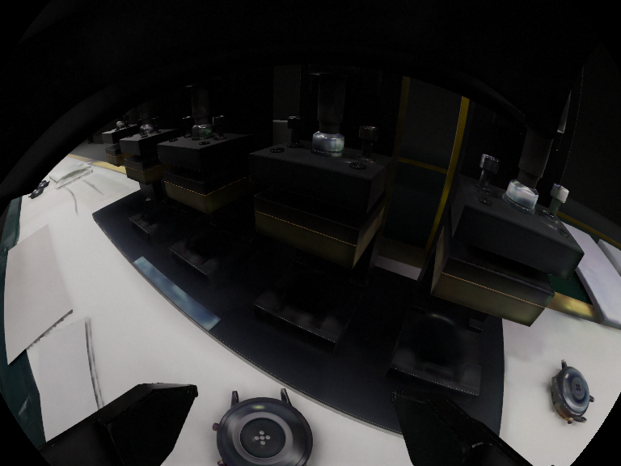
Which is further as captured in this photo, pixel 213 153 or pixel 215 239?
pixel 215 239

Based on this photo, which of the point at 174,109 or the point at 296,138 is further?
the point at 174,109

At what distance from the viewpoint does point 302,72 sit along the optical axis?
4.77 inches

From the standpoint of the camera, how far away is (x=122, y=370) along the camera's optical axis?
0.369 feet

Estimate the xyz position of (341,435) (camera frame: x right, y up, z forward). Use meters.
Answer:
(0.017, -0.113, 0.100)

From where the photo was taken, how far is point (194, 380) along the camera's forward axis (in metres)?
0.12

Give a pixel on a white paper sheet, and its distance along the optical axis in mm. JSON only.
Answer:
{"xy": [51, 303], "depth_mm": 134}

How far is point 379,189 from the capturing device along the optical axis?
107 mm

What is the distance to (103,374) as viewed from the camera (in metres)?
0.10

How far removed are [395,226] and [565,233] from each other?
24.1 cm

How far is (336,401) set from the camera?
0.11m

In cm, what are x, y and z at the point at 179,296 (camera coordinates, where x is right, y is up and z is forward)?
(-10.5, -5.1, 16.8)

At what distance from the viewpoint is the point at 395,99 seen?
4.16 inches

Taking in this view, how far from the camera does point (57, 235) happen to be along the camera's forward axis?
9.05 inches

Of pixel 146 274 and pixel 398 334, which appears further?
pixel 146 274

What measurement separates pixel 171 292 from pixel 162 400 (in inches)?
5.19

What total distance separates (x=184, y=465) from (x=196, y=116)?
0.728ft

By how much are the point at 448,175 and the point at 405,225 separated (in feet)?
0.40
